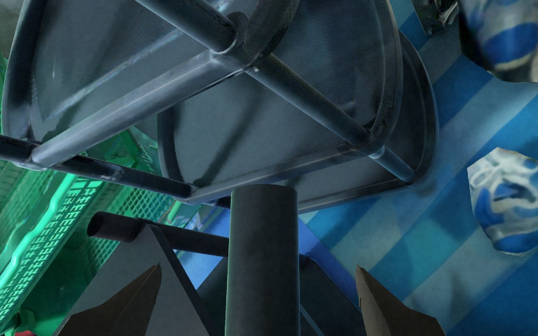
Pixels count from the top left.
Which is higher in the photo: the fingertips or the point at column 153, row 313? the fingertips
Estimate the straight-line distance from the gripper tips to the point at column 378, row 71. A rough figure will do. approx. 0.42m
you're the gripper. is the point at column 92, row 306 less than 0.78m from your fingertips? yes
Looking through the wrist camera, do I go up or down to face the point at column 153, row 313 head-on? down
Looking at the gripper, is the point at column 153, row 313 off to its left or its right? left
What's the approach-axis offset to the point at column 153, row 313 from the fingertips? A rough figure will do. approx. 0.21m
